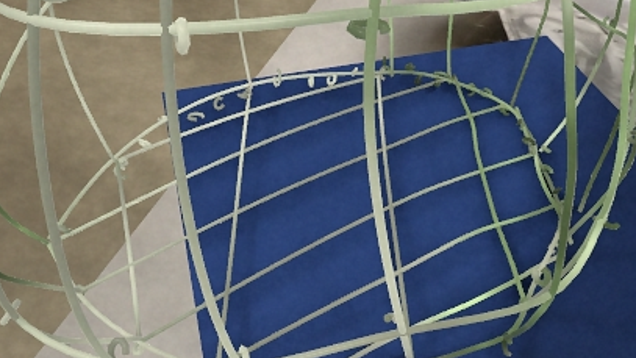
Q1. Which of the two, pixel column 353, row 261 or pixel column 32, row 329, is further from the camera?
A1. pixel column 353, row 261

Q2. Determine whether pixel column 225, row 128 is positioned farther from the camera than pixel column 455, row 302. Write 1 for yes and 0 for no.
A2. 1

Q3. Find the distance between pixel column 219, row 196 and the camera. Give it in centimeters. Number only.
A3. 29.1

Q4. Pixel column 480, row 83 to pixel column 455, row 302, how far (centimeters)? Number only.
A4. 15.9

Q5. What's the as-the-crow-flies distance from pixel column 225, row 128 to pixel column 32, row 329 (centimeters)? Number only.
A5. 17.7

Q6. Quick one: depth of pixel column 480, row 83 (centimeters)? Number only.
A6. 36.0

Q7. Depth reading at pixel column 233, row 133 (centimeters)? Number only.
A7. 32.2

